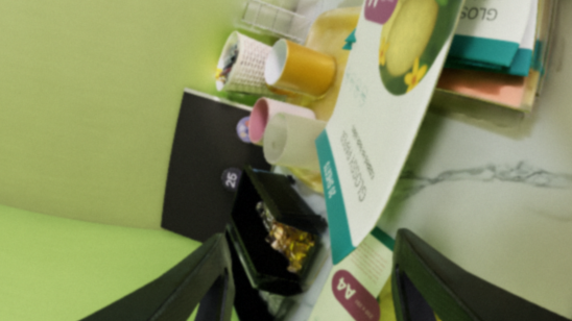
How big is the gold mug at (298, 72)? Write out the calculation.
Physical size: about 12.7 cm
Edge pixels: (266, 61), (331, 83)
Apparent size = sqrt((331 - 266)^2 + (83 - 61)^2) = 69 px
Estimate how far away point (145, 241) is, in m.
0.61
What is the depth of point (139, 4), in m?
0.51
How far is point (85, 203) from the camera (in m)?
0.55
